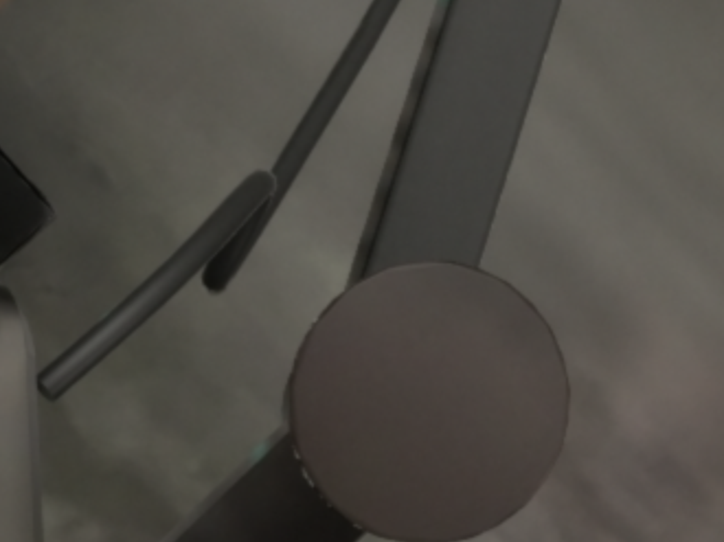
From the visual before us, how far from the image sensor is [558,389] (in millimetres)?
344

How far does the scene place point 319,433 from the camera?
0.339 metres

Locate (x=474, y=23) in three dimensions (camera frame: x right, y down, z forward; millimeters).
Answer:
(21, -47, 411)

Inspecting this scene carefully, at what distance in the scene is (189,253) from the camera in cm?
28.9

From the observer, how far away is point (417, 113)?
40.9cm

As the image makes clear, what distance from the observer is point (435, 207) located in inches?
16.03

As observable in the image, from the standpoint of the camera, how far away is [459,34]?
0.410 m

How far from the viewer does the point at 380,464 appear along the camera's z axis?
340 millimetres

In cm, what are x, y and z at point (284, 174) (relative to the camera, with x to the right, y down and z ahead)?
(-1.2, -1.5, 33.7)

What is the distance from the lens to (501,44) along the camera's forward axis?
0.411 m

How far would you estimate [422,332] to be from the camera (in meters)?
0.342

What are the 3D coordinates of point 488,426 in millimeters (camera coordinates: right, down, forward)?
(20, 24, 342)
